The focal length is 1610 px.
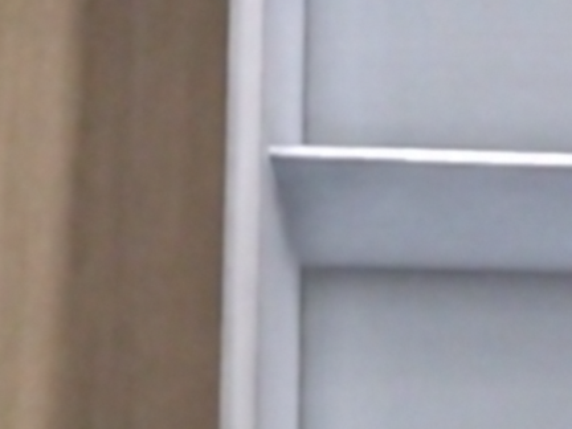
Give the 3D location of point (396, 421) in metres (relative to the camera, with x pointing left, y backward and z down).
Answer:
(-0.013, -0.193, 0.025)

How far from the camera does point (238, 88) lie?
0.406 feet

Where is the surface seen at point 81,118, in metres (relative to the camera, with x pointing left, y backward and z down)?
(0.026, -0.208, -0.012)

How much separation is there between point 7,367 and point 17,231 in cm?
1.7

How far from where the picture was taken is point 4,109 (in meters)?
0.208

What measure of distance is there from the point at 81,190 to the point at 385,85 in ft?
0.133

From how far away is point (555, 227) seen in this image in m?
0.172

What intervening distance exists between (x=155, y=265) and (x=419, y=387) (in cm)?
3.7

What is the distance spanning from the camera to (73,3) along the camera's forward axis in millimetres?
211

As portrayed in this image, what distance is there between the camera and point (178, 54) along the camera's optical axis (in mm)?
210

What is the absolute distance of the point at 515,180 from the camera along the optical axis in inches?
6.00

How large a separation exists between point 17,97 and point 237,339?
9.7 centimetres

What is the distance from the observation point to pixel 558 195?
0.158 meters

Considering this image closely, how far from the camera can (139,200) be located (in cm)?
20.6

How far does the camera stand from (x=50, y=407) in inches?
7.88

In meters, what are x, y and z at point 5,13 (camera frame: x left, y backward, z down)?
(0.036, -0.211, -0.026)
